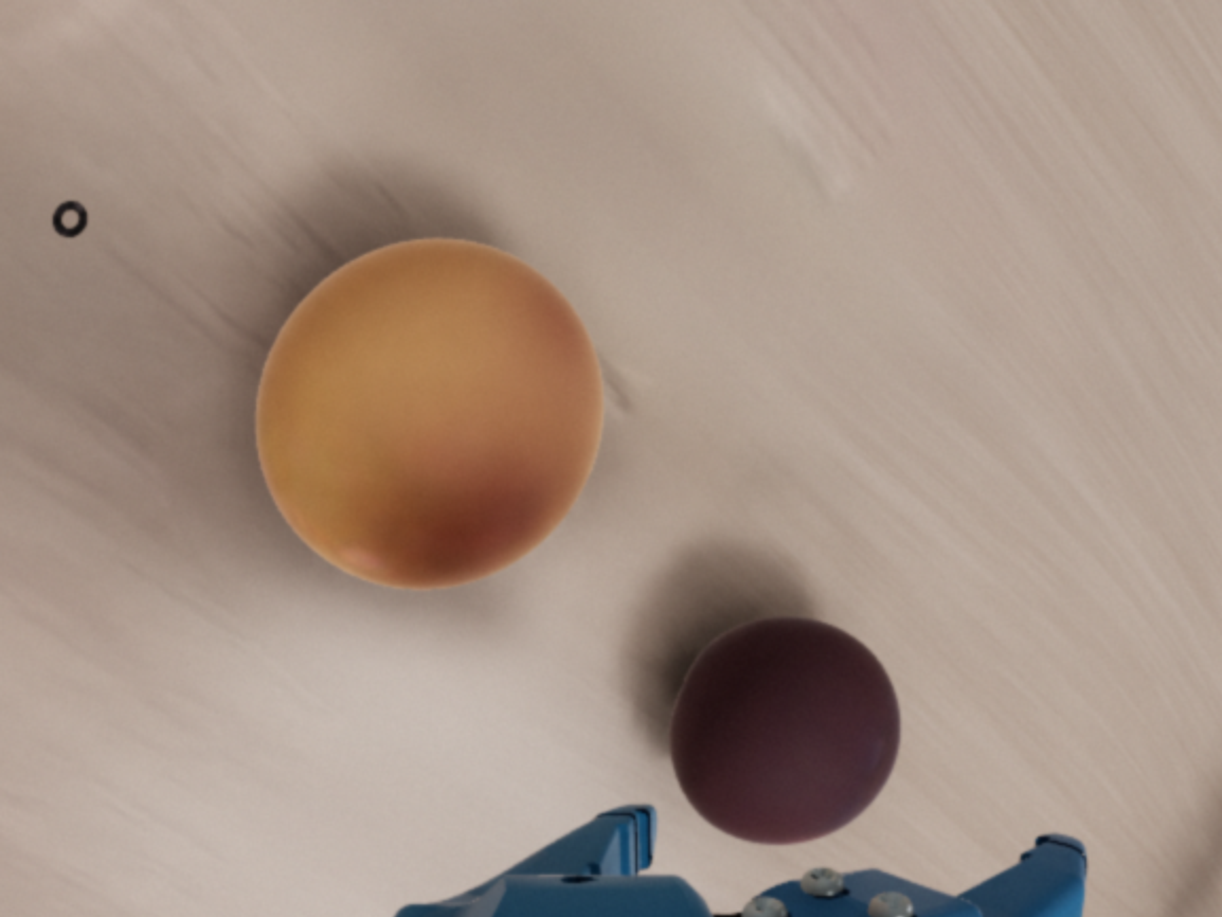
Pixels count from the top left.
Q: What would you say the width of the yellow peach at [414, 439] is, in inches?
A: 2.3 inches.
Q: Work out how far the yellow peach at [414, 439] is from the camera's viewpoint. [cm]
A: 16.6 centimeters.
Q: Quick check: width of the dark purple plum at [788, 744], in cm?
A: 5.1 centimeters.
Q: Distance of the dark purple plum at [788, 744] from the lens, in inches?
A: 8.9 inches.
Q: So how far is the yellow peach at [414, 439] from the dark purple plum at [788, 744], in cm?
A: 10.2 centimeters.
